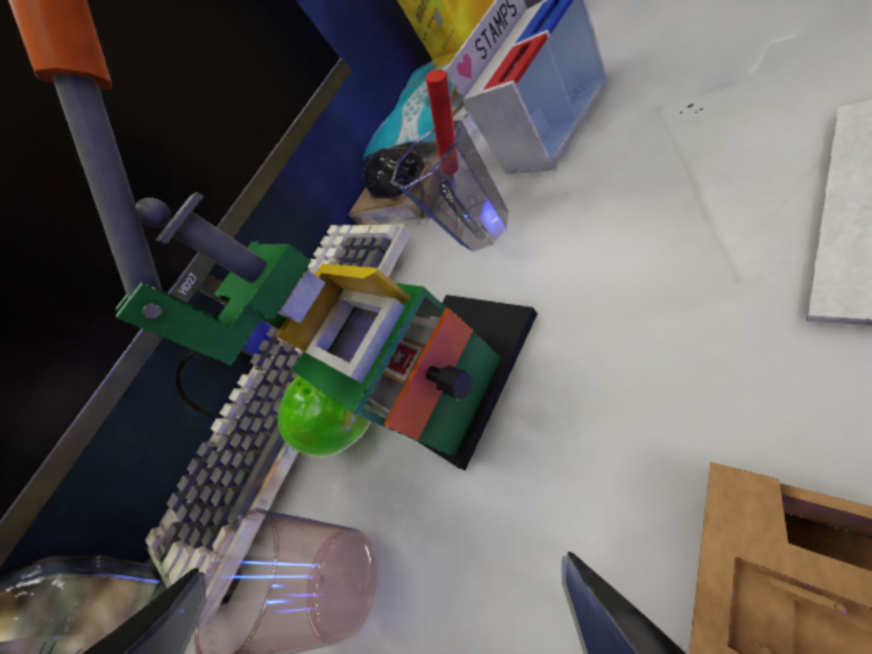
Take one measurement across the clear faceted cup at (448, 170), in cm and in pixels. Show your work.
Actual span ≈ 12.0 cm
Endpoints: (415, 141), (506, 223)
Span in the image = √((506 − 415)² + (223 − 141)²) = 122 px
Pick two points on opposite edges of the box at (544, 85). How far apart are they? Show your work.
Actual span ≈ 14.2 cm
Endpoints: (471, 33), (587, 117)
Span in the image = √((587 − 471)² + (117 − 33)²) = 143 px
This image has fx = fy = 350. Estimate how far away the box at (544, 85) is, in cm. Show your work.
Depth = focal length × actual span / span in the image = 350 × 14.2 / 143 = 34.8 cm
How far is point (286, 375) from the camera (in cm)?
38.7
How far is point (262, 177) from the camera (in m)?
0.35
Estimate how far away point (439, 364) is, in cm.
22.1
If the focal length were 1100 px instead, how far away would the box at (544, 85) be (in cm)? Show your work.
Depth = focal length × actual span / span in the image = 1100 × 14.2 / 143 = 109.2 cm
